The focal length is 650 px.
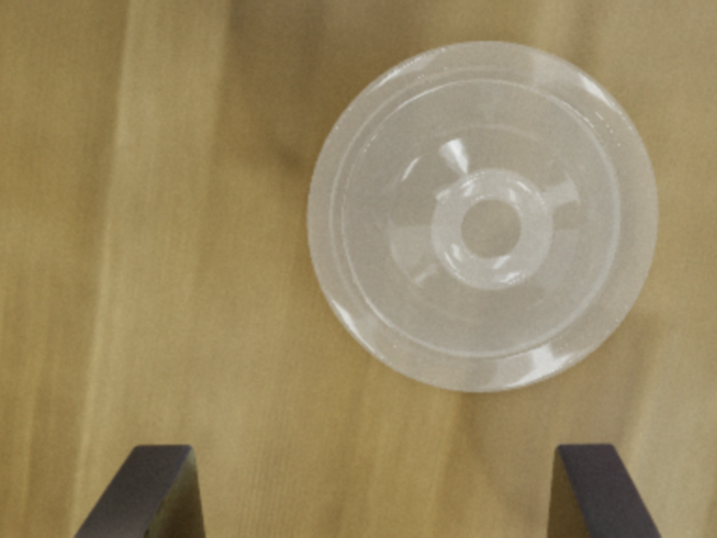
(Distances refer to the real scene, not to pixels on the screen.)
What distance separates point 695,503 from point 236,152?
170 millimetres

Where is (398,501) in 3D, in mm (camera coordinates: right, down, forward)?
(12, 70, 196)

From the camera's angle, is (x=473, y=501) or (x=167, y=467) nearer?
(x=167, y=467)

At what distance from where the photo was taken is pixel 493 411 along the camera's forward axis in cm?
19.0

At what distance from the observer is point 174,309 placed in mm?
192

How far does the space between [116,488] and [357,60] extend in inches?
5.30

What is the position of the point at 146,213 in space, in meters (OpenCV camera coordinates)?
(-0.060, -0.016, 0.189)

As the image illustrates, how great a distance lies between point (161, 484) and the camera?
0.07 m

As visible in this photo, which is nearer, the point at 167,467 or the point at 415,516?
the point at 167,467

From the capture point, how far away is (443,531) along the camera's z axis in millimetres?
197

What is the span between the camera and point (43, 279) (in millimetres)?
194

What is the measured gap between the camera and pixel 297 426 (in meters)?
0.20

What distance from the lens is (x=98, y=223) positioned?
0.624 ft

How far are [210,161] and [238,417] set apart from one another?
75 millimetres

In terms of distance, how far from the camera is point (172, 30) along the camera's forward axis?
0.18 metres

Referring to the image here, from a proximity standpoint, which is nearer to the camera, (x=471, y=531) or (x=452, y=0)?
(x=452, y=0)

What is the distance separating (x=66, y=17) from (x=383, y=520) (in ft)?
0.55
